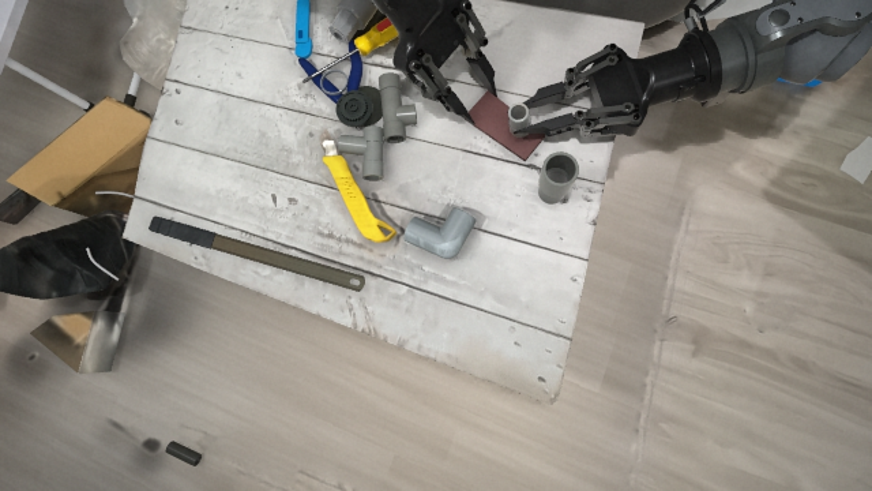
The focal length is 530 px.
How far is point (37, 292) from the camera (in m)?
0.72
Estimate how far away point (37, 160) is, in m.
0.75
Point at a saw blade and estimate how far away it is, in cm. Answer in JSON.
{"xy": [319, 270], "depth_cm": 58.4}
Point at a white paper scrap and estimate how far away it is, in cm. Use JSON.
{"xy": [853, 165], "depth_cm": 75.9}
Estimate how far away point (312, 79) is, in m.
0.62
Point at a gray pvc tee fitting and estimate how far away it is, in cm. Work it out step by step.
Pixel: (387, 89)
Edge pixels: (395, 73), (401, 141)
Apparent size = sqrt((401 - 395)^2 + (141 - 73)^2) = 68 px
Physical size: about 7.5 cm
Distance from the camera = focal length * physical size / apparent size = 530 * 7.5 / 68 = 58.5 cm
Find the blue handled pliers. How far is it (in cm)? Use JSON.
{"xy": [353, 77], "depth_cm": 60.8}
